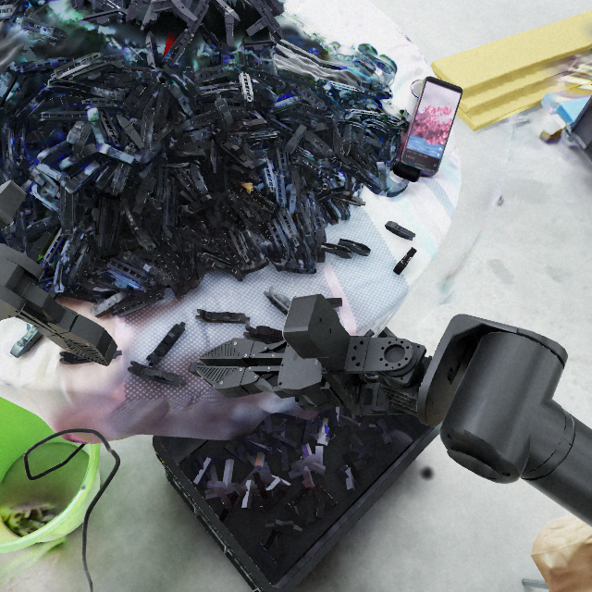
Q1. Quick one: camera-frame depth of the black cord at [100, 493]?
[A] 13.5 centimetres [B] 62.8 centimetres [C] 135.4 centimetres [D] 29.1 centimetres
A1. [B]

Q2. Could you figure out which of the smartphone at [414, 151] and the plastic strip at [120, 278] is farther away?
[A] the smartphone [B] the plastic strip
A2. [A]

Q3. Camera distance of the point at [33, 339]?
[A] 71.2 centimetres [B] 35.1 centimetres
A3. [A]

